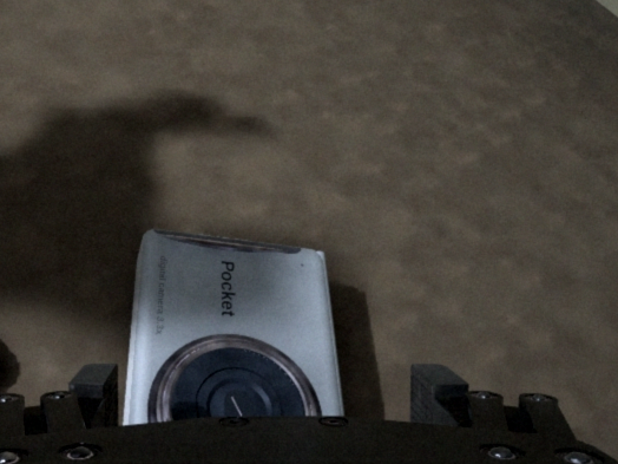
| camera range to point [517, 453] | 4.2 inches |
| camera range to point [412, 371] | 6.7 inches |
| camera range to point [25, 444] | 3.9 inches |
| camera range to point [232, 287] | 8.9 inches |
